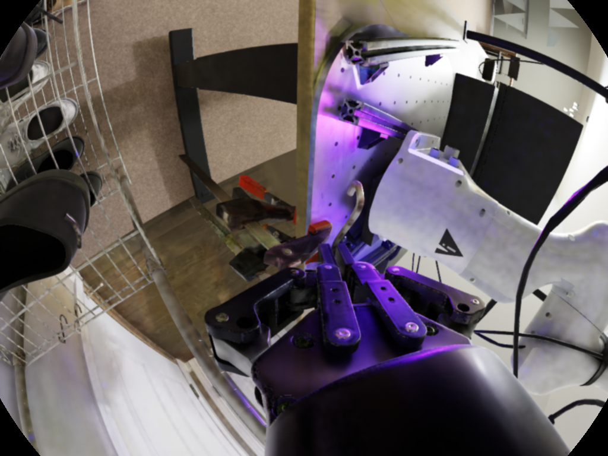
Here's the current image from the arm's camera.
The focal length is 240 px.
<question>What's the distance from my viewpoint to the wire rack at <213, 371>, in centimetres? Leave out the unit.</question>
<answer>21.9</answer>
<question>Identify the one closer to the camera: the steel hook at <357, 186> or the surface at <282, 211>.</question>
<answer>steel hook at <357, 186></answer>
<question>The surface at <533, 218> and the surface at <262, 13>: which of them is farther from the lens?</question>
<answer>surface at <262, 13></answer>
<question>How far do you reckon the steel hook at <357, 186> is from the surface at <533, 218>, in centimetres? Leave out the unit.</question>
<answer>75.3</answer>
<question>In three-dimensional space, how far apart are the surface at <309, 14> and the surface at <262, 13>, in centimetres? Leave out the unit.</question>
<answer>85.7</answer>
<question>Work out whether the surface at <287, 124> or the surface at <244, 390> is the more distant one.</question>
<answer>surface at <244, 390></answer>
<question>Which is nearer to the camera, would you say: the surface at <309, 14> or the surface at <255, 162>?</question>
<answer>surface at <309, 14></answer>
